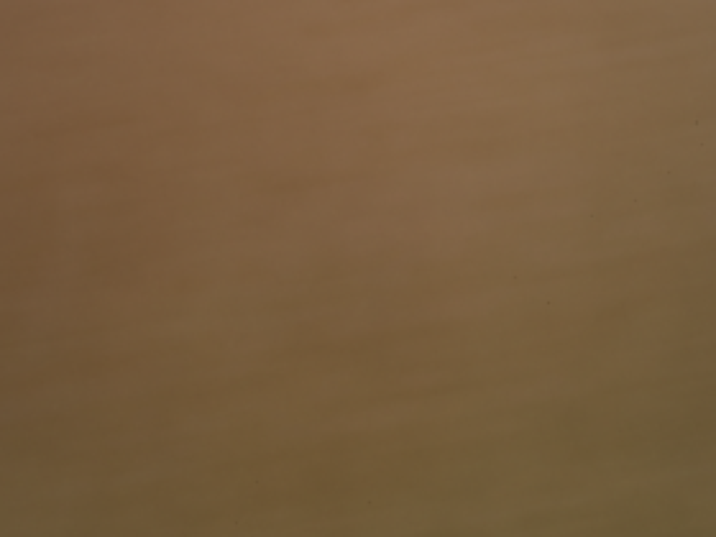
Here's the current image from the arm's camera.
Distance of the spot at <443, 185> from the lens?
Answer:
The spot at <443, 185> appears at a camera distance of 30.5 centimeters.
Estimate the distance between the camera and the spot at <205, 349>.
Answer:
From where the picture was taken, the spot at <205, 349> is about 29.7 centimeters away.
Estimate depth: the spot at <95, 328>.
Answer:
Measured from the camera, the spot at <95, 328> is 29.8 centimeters away.
Please tell me the depth of the spot at <149, 218> as seen from the camera.
Answer:
From the viewpoint of this photo, the spot at <149, 218> is 30.3 centimeters away.
Work out how far the spot at <548, 216> is from the camera's viewpoint.
Answer:
The range from the camera to the spot at <548, 216> is 30.3 centimeters.
Compute the depth of the spot at <627, 318> in camera coordinates.
Answer:
As far as I can tell, the spot at <627, 318> is 29.7 centimeters from the camera.
